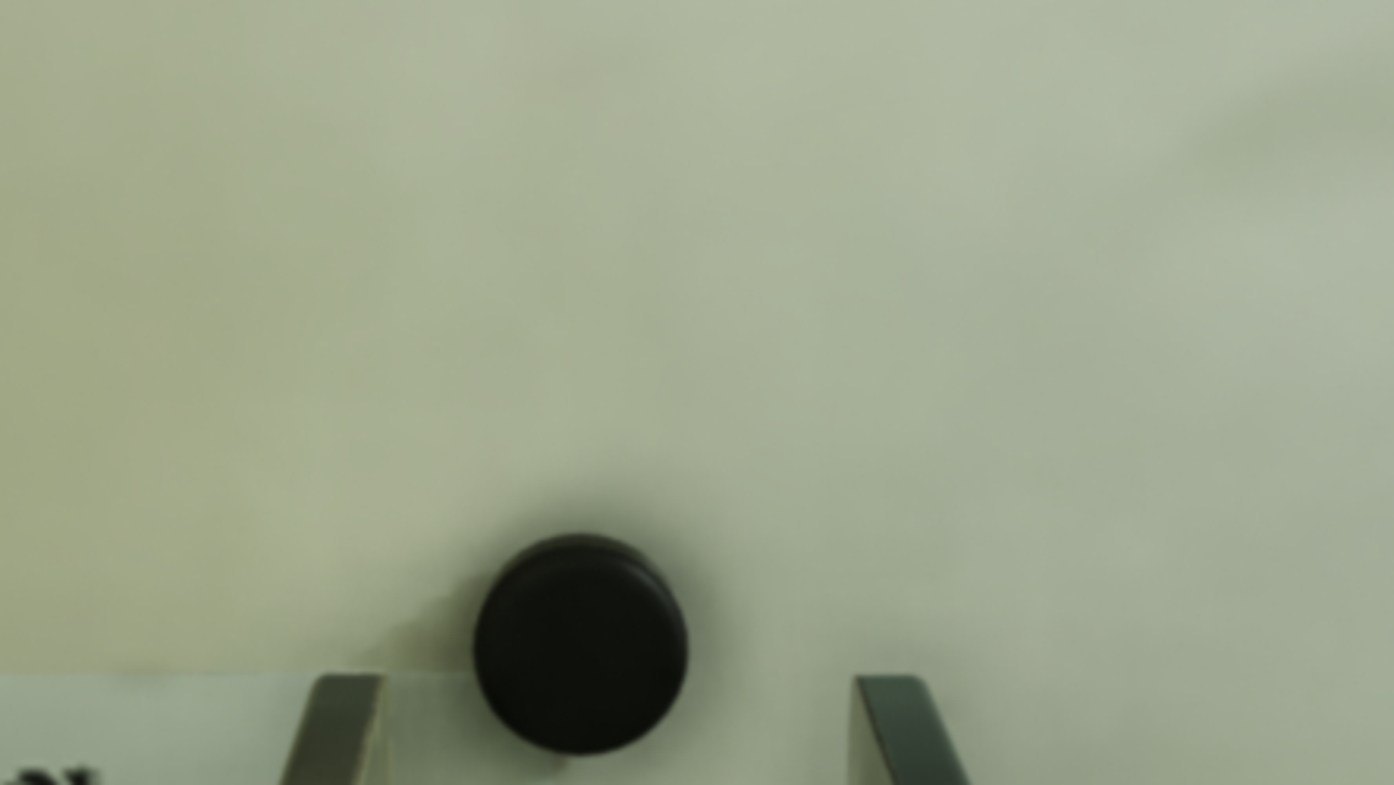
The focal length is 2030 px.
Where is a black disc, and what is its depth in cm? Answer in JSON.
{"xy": [576, 673], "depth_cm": 20.0}
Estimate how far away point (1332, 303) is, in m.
0.199
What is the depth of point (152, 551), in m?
0.205
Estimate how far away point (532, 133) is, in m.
0.195
